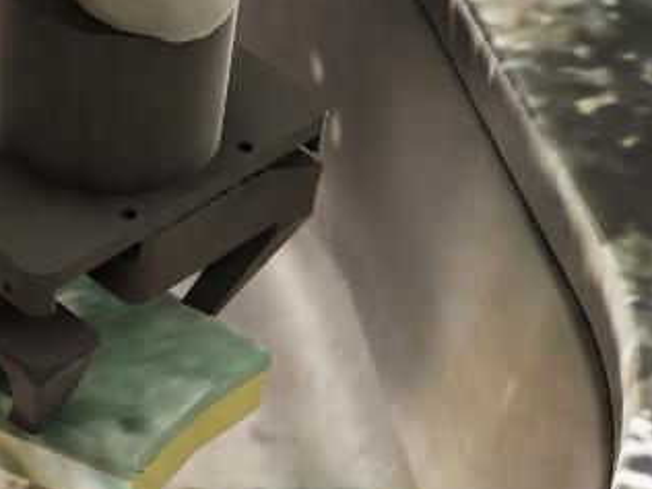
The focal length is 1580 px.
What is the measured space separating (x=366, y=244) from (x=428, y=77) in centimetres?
7.6

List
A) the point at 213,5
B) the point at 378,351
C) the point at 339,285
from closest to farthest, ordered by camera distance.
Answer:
the point at 213,5, the point at 378,351, the point at 339,285

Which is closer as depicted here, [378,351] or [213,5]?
[213,5]

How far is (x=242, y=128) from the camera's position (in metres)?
0.397

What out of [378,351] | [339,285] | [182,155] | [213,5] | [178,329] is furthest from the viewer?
[339,285]

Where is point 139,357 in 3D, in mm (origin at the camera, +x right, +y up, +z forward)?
(-51, -31, 430)

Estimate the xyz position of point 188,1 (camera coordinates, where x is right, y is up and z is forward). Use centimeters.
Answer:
(-2.9, 5.1, 33.2)

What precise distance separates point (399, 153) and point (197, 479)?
123mm

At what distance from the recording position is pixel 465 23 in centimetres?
43.6

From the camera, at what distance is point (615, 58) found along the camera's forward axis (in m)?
0.417

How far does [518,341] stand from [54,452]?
0.405 ft

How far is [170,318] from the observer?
0.447 meters

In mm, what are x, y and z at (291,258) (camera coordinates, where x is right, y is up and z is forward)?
(-12, -5, 563)

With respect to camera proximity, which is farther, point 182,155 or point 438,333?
point 438,333

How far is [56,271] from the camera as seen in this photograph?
13.75 inches

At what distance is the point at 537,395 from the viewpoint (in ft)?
1.276

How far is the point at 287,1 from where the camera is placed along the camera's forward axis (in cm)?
53.7

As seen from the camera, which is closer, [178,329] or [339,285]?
[178,329]

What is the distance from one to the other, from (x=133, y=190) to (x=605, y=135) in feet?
0.381

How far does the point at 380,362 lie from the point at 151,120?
0.553 ft

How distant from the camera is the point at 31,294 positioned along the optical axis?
0.352m

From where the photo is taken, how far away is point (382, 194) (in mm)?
507

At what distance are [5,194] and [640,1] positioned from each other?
0.188 meters
